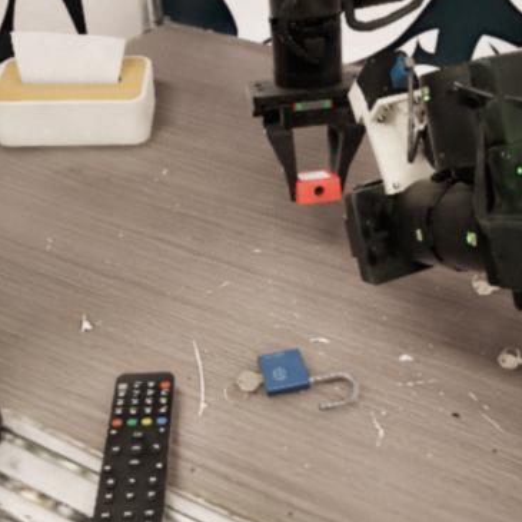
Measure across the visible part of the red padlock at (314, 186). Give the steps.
Physical size ≈ 3.9 cm
Edges: (296, 189), (340, 184)
Apparent size = sqrt((340 - 296)^2 + (189 - 184)^2) = 44 px
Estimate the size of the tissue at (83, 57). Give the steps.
Physical size ≈ 12.3 cm
Edges: (15, 57), (122, 57)
Apparent size = 122 - 15 = 107 px
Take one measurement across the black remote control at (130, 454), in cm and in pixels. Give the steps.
Physical size ≈ 4.7 cm
Edges: (103, 452), (168, 458)
Apparent size = sqrt((168 - 103)^2 + (458 - 452)^2) = 65 px
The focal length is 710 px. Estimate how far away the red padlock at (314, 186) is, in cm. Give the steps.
Depth = focal length * physical size / apparent size = 710 * 3.9 / 44 = 62.9 cm
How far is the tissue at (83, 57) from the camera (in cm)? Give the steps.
Depth = focal length * physical size / apparent size = 710 * 12.3 / 107 = 81.6 cm
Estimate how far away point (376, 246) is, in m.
0.47
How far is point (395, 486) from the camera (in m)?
0.51
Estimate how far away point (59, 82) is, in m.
0.84
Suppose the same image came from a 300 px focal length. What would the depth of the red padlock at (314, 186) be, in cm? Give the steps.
Depth = focal length * physical size / apparent size = 300 * 3.9 / 44 = 26.6 cm
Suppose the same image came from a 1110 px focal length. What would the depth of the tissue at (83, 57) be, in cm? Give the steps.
Depth = focal length * physical size / apparent size = 1110 * 12.3 / 107 = 127.6 cm
